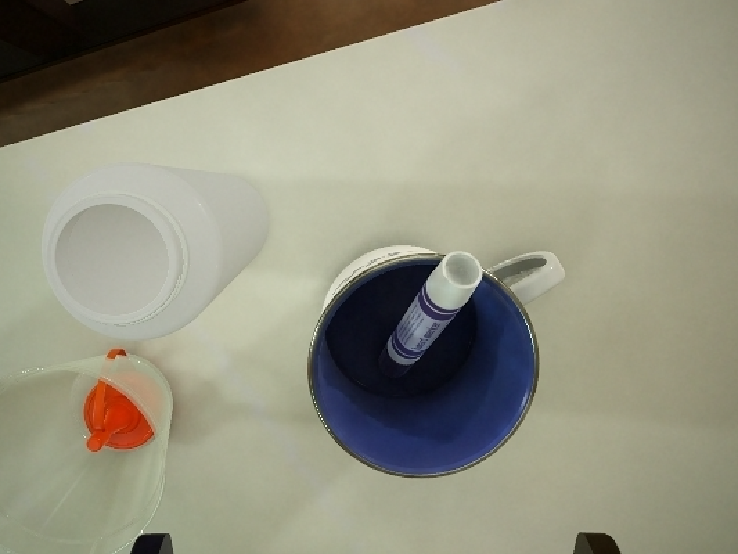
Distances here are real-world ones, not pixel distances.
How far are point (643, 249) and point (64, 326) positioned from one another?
1.061 ft

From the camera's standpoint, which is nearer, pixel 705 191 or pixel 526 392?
pixel 526 392

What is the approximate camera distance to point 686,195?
0.339 m

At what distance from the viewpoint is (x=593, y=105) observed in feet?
1.076

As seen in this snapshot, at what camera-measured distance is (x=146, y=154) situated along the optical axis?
0.316 meters

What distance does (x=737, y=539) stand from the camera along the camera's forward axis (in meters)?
0.373

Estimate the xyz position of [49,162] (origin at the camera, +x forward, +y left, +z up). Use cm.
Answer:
(31.3, 16.9, 6.1)

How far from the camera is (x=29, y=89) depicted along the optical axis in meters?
0.971

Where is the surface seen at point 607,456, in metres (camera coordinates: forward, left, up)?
(0.359, -0.139, -0.105)

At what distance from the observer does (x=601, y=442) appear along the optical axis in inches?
14.08

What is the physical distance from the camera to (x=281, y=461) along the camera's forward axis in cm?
34.6

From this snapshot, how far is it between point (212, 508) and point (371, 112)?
0.242 m

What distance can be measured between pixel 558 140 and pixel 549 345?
0.373ft

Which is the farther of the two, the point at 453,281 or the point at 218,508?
the point at 218,508

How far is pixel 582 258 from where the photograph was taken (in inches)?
13.39

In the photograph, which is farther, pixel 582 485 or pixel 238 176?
pixel 582 485

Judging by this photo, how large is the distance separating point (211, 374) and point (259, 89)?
158 millimetres

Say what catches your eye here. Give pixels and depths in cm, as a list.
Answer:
- white bottle (195, 237): 17.2 cm
